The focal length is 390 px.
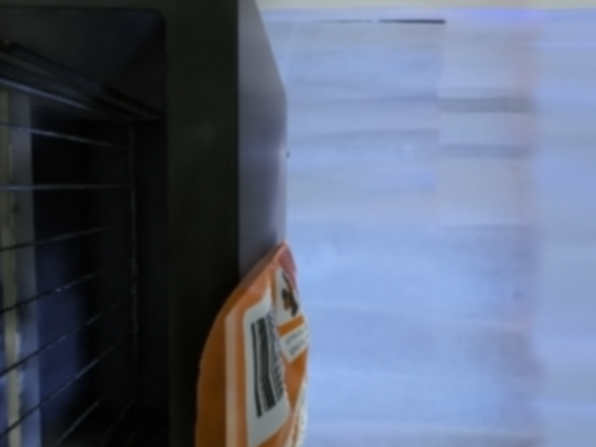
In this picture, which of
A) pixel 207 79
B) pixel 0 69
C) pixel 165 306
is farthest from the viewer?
pixel 165 306

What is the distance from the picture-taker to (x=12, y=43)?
0.456 ft

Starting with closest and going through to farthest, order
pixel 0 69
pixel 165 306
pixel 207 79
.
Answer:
pixel 207 79 → pixel 0 69 → pixel 165 306

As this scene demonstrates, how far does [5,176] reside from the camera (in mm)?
220

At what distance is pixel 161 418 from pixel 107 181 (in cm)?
20.6

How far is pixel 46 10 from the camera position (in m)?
0.113

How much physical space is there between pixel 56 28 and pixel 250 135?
2.90 inches

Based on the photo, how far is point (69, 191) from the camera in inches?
11.76

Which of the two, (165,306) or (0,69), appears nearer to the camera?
(0,69)

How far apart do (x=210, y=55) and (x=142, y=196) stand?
0.231 m

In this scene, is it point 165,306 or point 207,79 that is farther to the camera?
point 165,306

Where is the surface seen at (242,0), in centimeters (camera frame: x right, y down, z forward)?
(-1.9, -7.2, 12.1)

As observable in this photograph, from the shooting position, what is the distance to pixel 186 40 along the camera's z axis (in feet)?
0.374

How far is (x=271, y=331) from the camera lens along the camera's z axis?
98 mm

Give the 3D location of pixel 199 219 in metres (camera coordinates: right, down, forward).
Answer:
(-0.032, -0.002, 0.120)

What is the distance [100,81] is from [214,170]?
12.0 cm

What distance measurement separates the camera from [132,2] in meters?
0.112

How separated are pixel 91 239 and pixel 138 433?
0.160 meters

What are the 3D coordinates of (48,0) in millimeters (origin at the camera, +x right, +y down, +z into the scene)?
(-74, -66, 110)

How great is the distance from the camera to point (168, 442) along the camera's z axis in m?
0.305

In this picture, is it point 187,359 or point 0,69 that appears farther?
point 0,69

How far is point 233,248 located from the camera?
0.399ft

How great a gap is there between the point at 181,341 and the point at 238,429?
0.158ft
